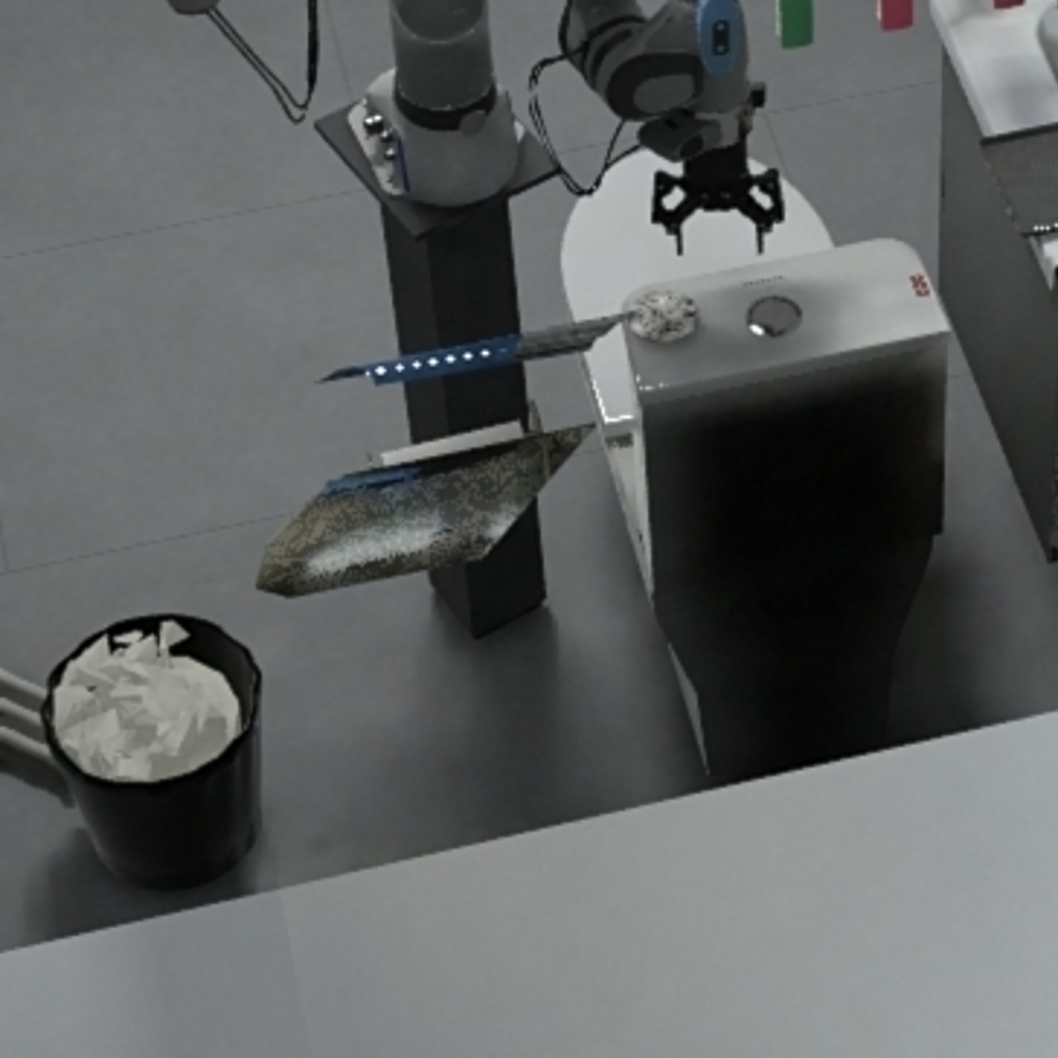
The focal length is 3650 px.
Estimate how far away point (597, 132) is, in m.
5.522
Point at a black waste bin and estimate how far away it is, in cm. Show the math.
Position in the image: (190, 821)
Edge pixels: (148, 616), (153, 889)
Span in pixels = sqrt((153 - 148)^2 + (889 - 616)^2) = 273 px
True span: about 33.6 cm
Distance = focal length * true span / span in pixels = 3650 * 33.6 / 273 = 449.2 cm
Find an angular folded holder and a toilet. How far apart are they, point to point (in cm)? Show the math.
Angular folded holder: at (393, 533), depth: about 415.3 cm
Toilet: at (760, 501), depth: about 430.7 cm
Gap in the image plane: about 41.0 cm
Depth gap = 430.7 - 415.3 = 15.4 cm
Distance = sqrt(gap in the image plane^2 + depth gap^2) = sqrt(41.0^2 + 15.4^2) = 43.8 cm
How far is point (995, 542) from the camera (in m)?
4.949
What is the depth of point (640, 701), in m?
4.747
